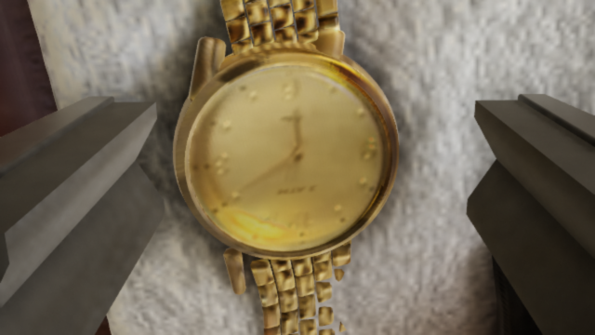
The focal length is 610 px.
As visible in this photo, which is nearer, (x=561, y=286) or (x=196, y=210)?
(x=561, y=286)

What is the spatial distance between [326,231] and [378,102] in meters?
0.027

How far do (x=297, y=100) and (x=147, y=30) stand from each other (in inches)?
1.15

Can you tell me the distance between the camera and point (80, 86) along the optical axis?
0.112m

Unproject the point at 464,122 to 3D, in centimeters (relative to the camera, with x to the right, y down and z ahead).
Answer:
(3.2, -0.9, 11.9)

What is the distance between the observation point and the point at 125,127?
0.291 feet

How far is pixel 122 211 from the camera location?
95 mm

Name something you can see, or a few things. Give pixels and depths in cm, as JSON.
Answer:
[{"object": "gold watch", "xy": [298, 166], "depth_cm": 11.1}]

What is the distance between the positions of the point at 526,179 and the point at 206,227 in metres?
0.057

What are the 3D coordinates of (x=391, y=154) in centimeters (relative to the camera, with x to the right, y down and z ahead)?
(1.7, -0.2, 11.1)

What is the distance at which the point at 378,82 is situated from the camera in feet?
0.381

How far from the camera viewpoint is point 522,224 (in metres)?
0.089

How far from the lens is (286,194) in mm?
113

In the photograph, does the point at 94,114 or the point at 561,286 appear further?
the point at 94,114

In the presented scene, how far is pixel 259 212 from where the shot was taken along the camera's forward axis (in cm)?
11.4

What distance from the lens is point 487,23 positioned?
0.372 ft

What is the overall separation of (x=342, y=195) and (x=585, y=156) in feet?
0.161

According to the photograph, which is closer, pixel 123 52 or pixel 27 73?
pixel 123 52
